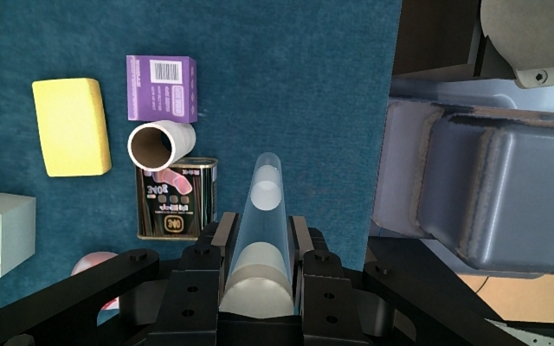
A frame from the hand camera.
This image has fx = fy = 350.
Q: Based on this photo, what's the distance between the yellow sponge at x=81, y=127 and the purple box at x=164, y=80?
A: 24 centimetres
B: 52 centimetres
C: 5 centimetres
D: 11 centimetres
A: D
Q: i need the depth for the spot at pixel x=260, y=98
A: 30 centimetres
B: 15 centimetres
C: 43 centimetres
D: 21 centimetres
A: C
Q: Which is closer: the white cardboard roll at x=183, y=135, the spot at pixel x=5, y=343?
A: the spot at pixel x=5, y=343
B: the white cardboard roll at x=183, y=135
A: A
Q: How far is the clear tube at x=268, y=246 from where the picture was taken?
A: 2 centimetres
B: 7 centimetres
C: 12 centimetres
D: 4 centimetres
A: C
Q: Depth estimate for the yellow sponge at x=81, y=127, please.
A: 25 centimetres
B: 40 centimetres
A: B
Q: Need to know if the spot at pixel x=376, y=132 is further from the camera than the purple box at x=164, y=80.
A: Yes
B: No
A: A
